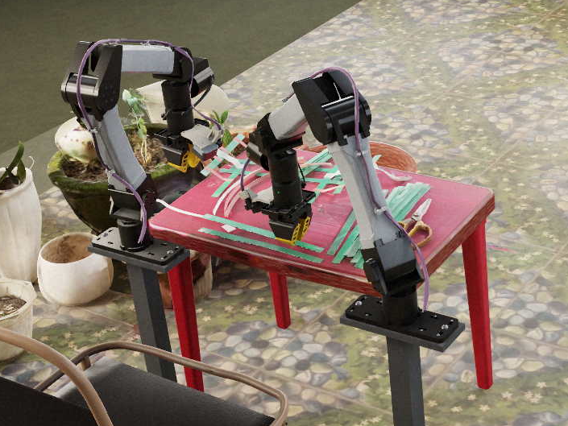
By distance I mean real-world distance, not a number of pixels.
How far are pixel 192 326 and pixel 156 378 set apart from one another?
12.77 inches

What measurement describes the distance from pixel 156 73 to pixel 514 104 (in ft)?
6.539

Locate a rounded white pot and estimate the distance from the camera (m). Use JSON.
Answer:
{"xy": [73, 276], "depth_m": 3.358}

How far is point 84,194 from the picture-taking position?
3.495 meters

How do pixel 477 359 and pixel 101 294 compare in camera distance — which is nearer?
pixel 477 359

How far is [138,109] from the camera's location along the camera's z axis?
138.79 inches

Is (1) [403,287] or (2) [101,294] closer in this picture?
(1) [403,287]

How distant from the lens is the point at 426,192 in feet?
8.879

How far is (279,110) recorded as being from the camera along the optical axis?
2367 mm

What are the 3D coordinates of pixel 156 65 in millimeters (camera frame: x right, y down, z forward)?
(-251, -291, 2516)

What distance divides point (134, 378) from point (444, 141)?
179.9 cm

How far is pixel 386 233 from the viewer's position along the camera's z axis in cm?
220.4

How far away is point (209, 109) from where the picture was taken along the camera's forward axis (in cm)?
380.6

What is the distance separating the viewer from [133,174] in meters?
2.511

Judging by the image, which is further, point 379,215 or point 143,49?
point 143,49

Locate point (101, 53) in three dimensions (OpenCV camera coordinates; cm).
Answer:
(-34.0, -29.7, 237.7)

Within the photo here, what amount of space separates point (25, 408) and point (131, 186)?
0.611 m

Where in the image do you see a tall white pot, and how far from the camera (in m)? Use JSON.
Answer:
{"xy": [12, 223], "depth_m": 3.404}

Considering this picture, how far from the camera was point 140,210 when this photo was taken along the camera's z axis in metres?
2.537

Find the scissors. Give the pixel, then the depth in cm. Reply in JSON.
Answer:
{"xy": [420, 225], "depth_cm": 256.3}
